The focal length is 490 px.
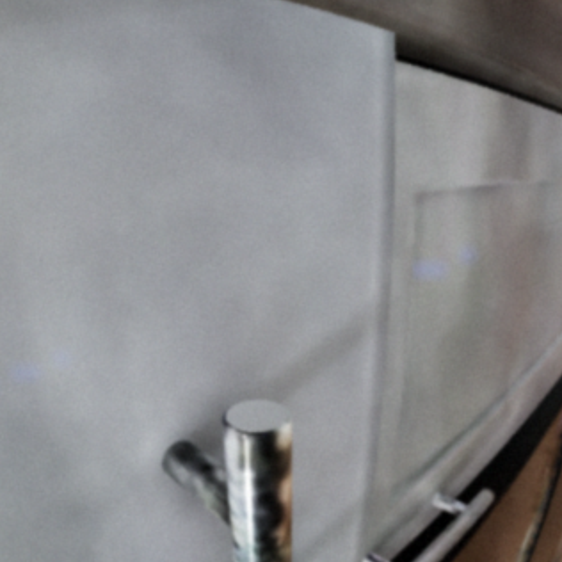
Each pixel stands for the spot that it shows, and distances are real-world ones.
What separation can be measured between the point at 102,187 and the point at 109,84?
0.019 m

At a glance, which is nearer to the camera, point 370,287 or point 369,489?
point 370,287

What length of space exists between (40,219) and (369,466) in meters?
0.144

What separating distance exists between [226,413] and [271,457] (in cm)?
1.1

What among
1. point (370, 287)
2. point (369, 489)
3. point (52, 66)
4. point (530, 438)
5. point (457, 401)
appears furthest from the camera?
point (530, 438)

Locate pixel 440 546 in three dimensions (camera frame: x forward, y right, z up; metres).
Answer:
(0.258, 0.096, -0.161)

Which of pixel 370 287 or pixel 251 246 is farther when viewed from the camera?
pixel 370 287

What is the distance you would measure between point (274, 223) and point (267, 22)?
1.88 inches

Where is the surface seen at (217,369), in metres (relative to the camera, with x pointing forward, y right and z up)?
(0.113, -0.015, -0.021)

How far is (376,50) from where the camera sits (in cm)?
13.0

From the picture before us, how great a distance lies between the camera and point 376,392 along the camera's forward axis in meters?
0.164

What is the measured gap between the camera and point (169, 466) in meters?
0.104

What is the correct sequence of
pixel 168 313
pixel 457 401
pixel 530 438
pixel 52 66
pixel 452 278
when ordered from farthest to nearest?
pixel 530 438 > pixel 457 401 > pixel 452 278 > pixel 168 313 > pixel 52 66

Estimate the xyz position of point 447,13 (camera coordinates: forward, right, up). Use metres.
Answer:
(0.201, 0.080, 0.126)

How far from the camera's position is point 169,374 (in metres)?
0.104

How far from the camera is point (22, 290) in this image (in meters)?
0.078

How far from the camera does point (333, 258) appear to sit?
134 millimetres

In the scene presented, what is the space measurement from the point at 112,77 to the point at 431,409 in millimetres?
266

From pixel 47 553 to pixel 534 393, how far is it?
1.525ft

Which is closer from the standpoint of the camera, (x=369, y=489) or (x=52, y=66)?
(x=52, y=66)

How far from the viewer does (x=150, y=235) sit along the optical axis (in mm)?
94

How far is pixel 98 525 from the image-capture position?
0.097 metres

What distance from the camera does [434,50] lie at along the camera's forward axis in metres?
0.232
